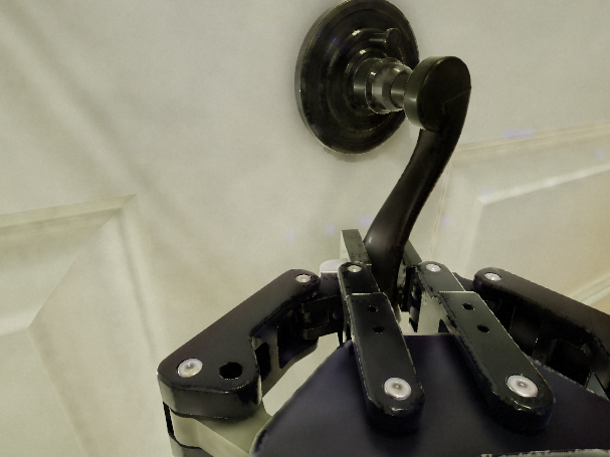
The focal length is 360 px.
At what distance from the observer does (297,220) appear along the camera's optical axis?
0.602ft

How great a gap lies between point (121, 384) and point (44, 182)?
112mm

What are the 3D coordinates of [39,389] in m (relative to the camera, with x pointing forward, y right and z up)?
(0.157, -0.112, -0.068)

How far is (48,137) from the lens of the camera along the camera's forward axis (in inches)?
4.78

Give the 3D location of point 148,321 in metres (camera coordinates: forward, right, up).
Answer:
(0.174, -0.074, -0.044)

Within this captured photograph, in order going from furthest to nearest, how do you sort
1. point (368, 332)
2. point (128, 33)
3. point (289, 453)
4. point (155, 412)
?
1. point (155, 412)
2. point (128, 33)
3. point (368, 332)
4. point (289, 453)

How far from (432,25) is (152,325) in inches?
7.71

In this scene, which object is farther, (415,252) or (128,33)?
(415,252)

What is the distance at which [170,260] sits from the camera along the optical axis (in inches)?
6.30

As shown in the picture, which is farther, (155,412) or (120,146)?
(155,412)

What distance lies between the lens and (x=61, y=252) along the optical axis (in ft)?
0.484

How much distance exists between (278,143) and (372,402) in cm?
11.8

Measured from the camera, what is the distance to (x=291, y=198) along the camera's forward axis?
176 millimetres

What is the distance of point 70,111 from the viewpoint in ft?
0.398

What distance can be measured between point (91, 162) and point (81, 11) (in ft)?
0.153

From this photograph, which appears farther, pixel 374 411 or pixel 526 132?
pixel 526 132

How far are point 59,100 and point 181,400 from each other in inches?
3.98

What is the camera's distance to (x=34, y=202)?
0.418 feet

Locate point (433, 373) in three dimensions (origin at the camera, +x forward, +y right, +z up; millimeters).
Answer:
(84, 30, -34)

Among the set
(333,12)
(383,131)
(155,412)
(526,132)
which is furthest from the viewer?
(526,132)

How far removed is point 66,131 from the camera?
123 mm

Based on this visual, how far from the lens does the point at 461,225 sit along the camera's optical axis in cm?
26.3

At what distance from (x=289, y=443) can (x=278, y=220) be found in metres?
0.118
